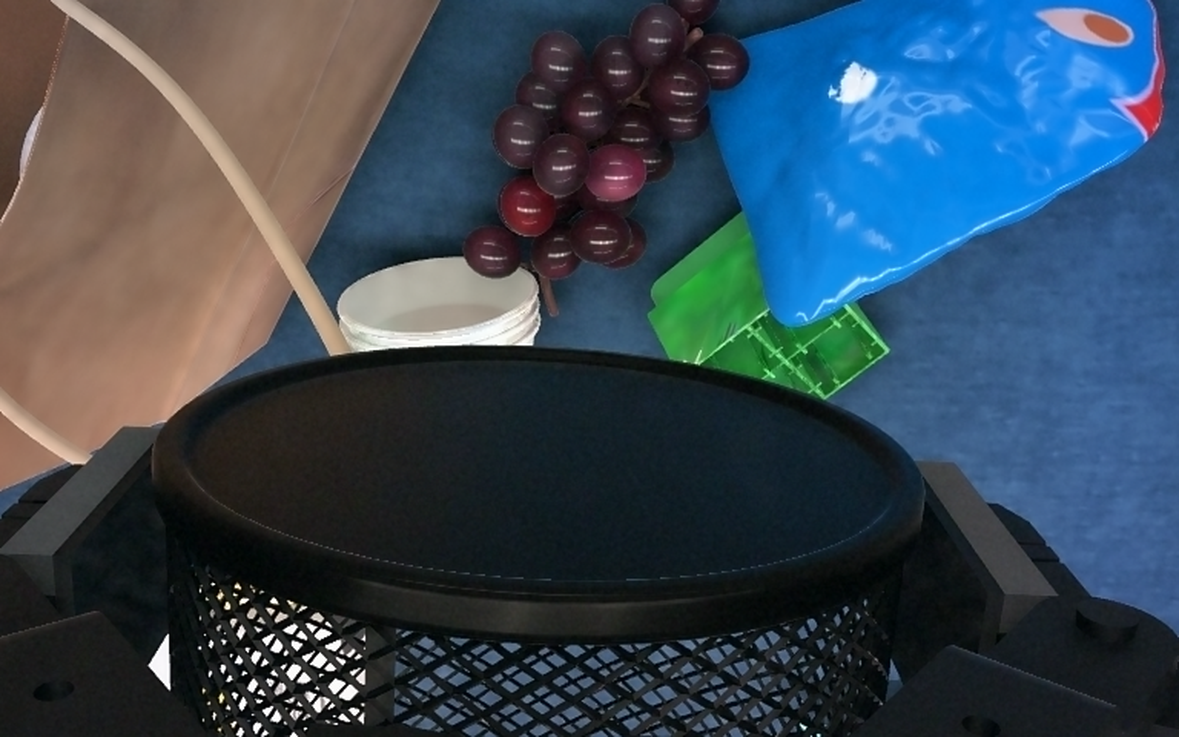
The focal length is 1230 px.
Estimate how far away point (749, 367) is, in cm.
47.1
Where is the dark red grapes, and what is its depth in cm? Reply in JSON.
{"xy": [659, 88], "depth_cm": 43.6}
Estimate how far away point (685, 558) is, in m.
0.11
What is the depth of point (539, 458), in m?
0.13
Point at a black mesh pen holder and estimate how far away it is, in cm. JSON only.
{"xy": [415, 499], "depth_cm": 11.9}
